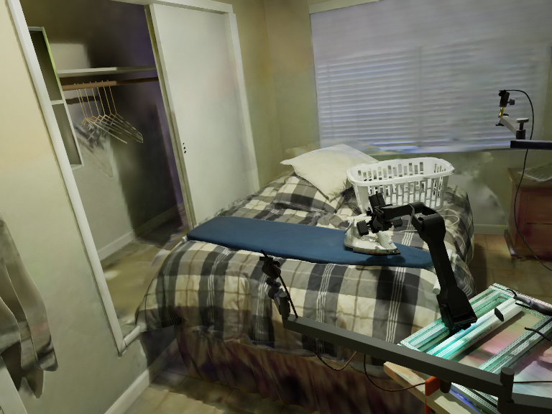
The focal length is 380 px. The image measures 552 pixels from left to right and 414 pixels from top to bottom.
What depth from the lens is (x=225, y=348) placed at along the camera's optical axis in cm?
184.2

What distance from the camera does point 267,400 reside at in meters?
1.92

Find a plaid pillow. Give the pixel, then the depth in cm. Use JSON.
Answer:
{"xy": [302, 195], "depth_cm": 242.0}

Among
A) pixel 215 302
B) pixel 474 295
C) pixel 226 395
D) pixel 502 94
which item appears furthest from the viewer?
pixel 226 395

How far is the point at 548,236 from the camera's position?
270.2 cm

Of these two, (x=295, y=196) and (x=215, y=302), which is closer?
(x=215, y=302)

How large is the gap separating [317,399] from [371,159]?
1.64m

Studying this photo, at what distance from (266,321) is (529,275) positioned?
6.731 ft

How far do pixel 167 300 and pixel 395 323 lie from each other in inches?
46.07

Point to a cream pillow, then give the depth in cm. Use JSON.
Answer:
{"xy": [328, 178], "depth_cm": 244.3}

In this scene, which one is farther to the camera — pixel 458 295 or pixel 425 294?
pixel 425 294

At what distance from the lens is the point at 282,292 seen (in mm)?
753

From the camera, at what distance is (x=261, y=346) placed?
1.74m

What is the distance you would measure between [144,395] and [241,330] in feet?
2.43

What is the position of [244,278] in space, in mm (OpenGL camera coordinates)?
(-154, -343, -1808)

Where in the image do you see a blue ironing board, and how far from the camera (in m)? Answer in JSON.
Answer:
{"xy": [238, 234], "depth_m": 2.094}

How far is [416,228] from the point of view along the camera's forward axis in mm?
1212

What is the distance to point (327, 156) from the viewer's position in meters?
2.58

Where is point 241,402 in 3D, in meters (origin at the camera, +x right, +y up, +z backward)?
(-0.174, -1.000, -1.924)

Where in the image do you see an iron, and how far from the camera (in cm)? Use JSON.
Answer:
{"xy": [357, 242], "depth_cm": 176.3}

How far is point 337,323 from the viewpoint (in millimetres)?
1563

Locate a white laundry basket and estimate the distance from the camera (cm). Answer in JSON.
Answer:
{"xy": [360, 189], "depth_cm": 219.6}
